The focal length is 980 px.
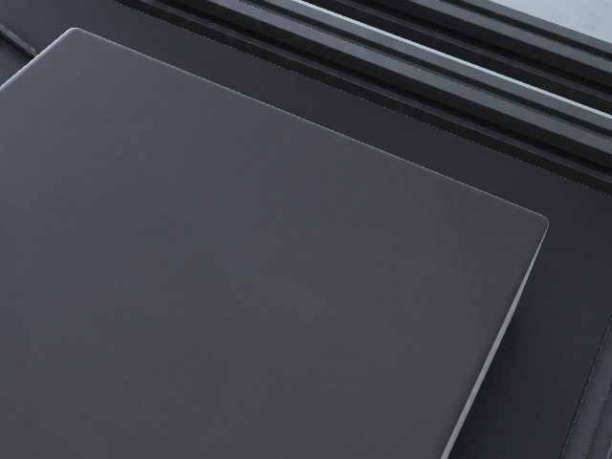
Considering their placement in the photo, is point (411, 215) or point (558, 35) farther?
point (558, 35)

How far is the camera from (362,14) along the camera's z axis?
65.1 centimetres

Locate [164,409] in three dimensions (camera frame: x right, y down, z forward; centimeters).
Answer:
(-5.1, 6.6, 35.8)

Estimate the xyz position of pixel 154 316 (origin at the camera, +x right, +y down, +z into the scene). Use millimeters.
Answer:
(-59, 34, 385)

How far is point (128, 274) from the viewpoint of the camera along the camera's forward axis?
398 mm

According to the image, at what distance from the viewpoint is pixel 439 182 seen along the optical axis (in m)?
0.451

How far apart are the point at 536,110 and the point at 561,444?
211 mm

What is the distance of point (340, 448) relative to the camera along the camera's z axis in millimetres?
353

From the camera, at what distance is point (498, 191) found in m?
0.551

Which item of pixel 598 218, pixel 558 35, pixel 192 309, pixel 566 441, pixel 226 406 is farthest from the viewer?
pixel 558 35

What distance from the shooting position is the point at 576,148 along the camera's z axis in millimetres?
553

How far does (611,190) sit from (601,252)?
5.2 centimetres

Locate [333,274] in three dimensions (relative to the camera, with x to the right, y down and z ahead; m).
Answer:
(0.011, 0.019, 0.408)

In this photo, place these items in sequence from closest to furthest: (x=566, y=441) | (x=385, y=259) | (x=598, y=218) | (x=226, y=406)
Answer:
1. (x=226, y=406)
2. (x=385, y=259)
3. (x=566, y=441)
4. (x=598, y=218)

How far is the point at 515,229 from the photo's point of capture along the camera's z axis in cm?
43.5

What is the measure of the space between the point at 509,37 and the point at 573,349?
0.725 ft

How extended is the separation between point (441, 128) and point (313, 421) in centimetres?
27.5

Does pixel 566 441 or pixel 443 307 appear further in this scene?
pixel 566 441

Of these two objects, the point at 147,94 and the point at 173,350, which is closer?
the point at 173,350

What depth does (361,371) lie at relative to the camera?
0.377m

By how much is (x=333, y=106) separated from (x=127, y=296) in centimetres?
23.7

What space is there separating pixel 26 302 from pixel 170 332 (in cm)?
5.8

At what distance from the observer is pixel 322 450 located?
0.352 metres
